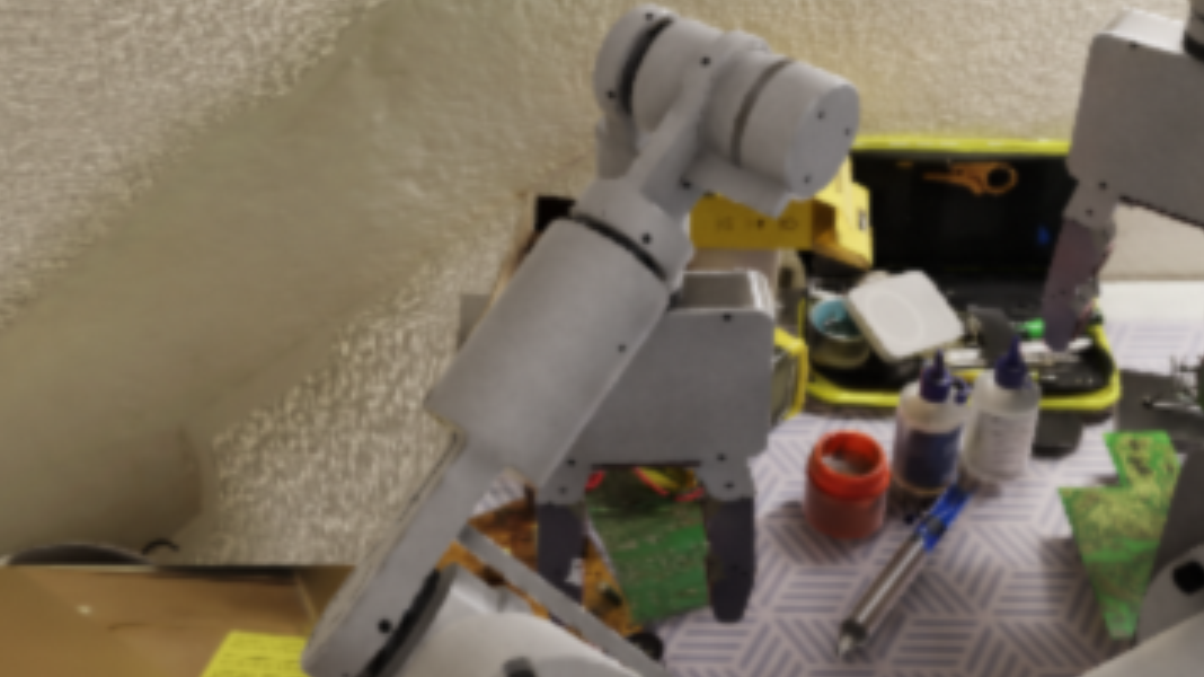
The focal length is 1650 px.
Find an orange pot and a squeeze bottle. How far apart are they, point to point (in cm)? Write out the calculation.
Orange pot: pixel (850, 475), depth ~ 130.4 cm
Squeeze bottle: pixel (1006, 434), depth ~ 130.7 cm
Gap across the image ~ 12.8 cm
Depth gap = 130.7 - 130.4 = 0.3 cm
Distance = sqrt(gap across the image**2 + depth gap**2) = sqrt(12.8**2 + 0.3**2) = 12.8 cm
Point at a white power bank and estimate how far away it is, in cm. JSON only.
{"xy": [921, 326], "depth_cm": 144.2}
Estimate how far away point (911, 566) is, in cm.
125.8
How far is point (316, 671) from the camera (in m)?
0.783
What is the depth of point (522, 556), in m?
1.317
